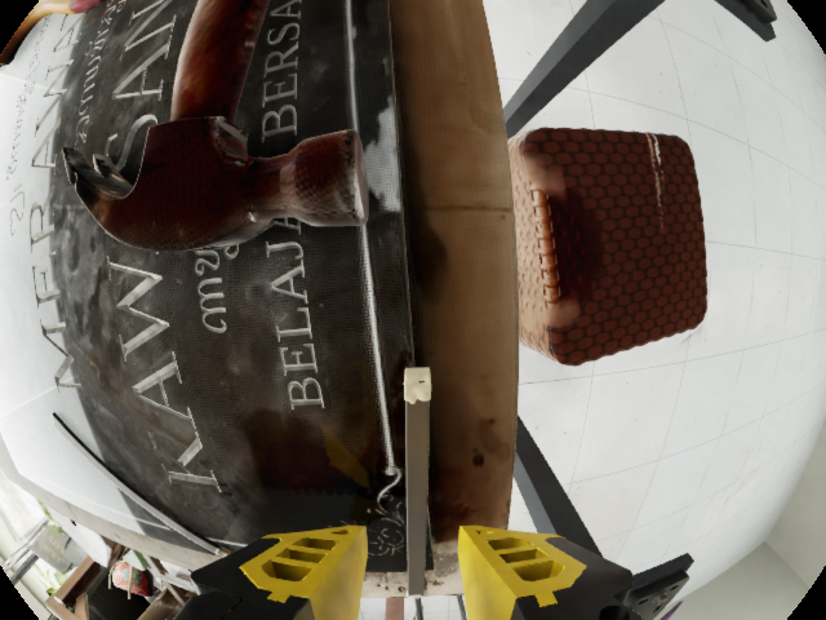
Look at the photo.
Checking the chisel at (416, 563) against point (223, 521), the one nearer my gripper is the chisel at (416, 563).
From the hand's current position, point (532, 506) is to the right.
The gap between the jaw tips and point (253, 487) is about 3 inches.
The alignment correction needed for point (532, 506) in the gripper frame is 6 inches right and 7 inches down.
